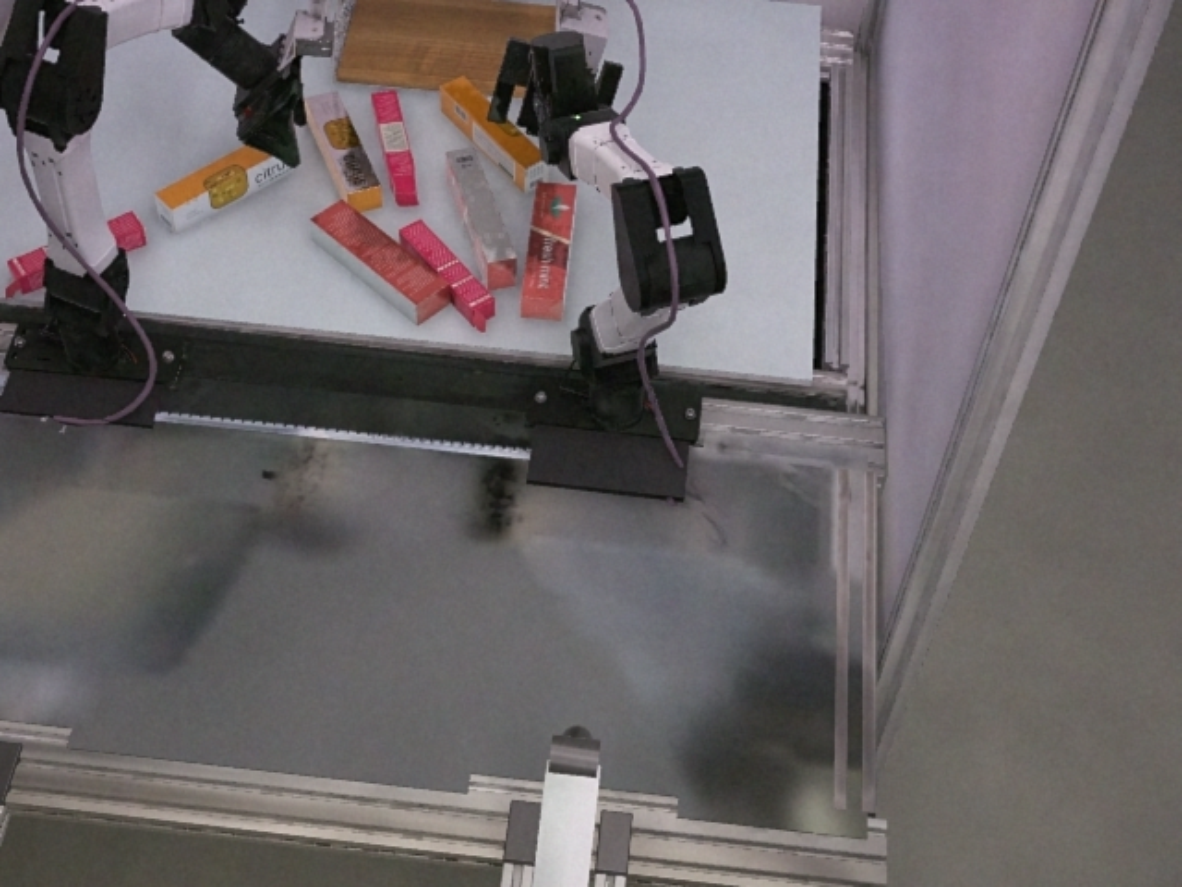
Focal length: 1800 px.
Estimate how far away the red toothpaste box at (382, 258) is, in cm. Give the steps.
Actual size ≈ 6.4 cm
Edges: (363, 282), (396, 242)
Size in pixels = √((396 − 363)² + (282 − 242)²) = 52 px
Depth = focal length × actual size ÷ size in pixels = 1800 × 6.4 ÷ 52 = 221.5 cm
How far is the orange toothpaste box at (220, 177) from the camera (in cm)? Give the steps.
Actual size ≈ 5.6 cm
Edges: (212, 162), (234, 203)
Size in pixels = √((234 − 212)² + (203 − 162)²) = 47 px
Depth = focal length × actual size ÷ size in pixels = 1800 × 5.6 ÷ 47 = 214.5 cm
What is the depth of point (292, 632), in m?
1.888
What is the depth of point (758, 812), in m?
1.787
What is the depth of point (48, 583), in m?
1.911
